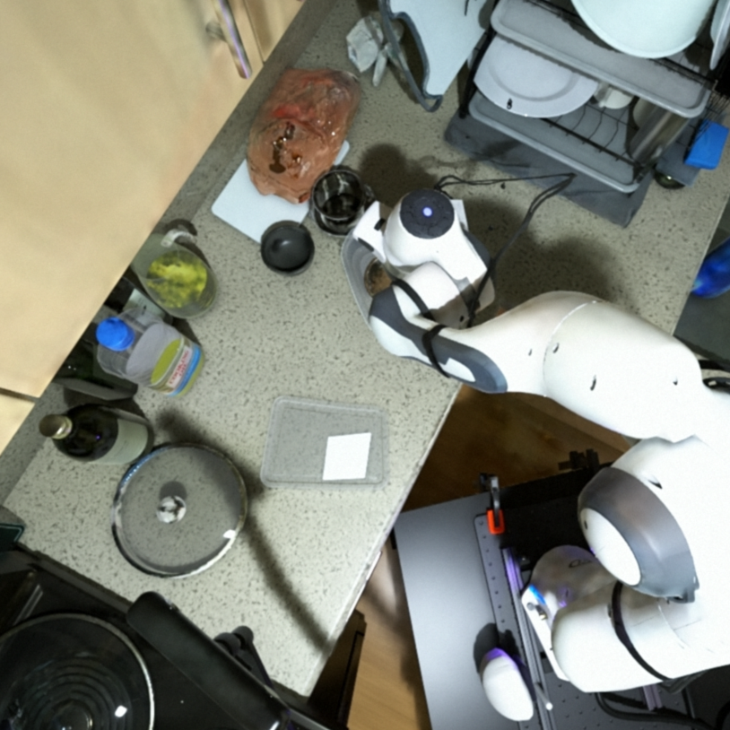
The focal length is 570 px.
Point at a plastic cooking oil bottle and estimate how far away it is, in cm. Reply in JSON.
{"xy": [174, 354], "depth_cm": 92.8}
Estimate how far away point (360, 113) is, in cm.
121.3
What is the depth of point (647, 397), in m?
0.46
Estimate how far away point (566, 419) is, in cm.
178.0
